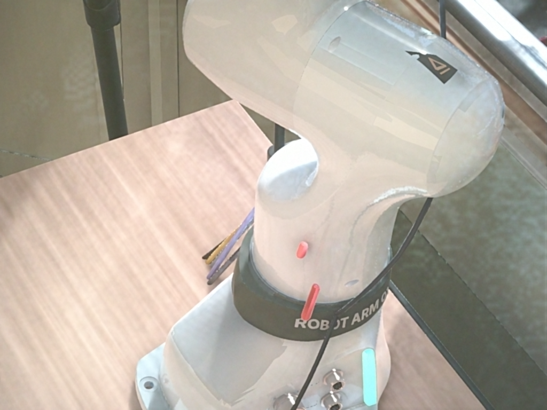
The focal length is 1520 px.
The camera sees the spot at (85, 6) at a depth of 166.8 centimetres.
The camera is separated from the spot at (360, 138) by 103.2 centimetres.
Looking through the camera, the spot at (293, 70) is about 104.7 centimetres away.
